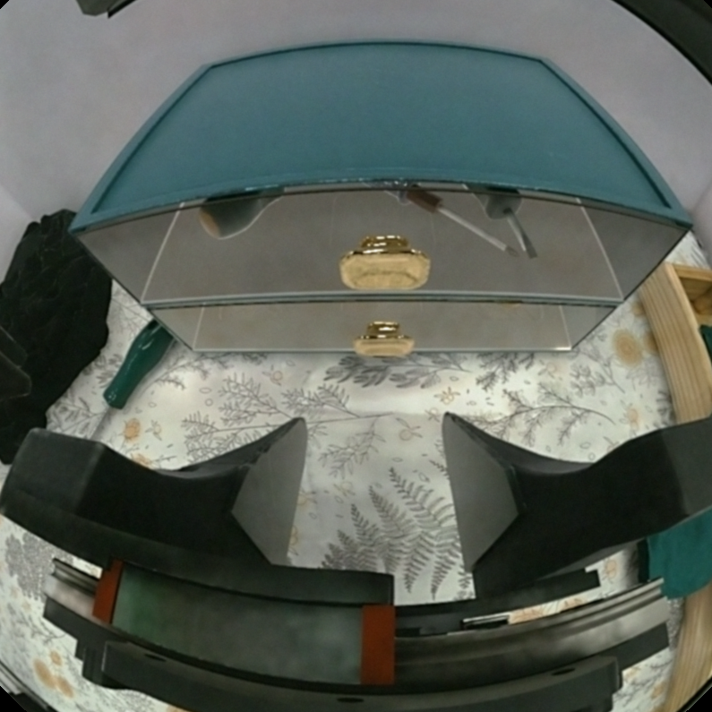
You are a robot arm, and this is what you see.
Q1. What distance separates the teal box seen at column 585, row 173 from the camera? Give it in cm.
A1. 11.9

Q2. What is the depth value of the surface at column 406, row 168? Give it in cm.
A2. 11.5

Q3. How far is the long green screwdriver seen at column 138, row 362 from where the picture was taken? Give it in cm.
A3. 24.8

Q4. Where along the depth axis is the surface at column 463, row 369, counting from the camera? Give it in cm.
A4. 25.5

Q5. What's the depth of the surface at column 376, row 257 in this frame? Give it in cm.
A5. 13.5

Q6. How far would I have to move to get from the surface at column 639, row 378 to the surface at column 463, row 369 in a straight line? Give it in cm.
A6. 18.2

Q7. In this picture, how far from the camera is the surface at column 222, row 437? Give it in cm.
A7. 24.6

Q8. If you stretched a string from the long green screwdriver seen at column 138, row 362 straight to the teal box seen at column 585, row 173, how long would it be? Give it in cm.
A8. 33.5

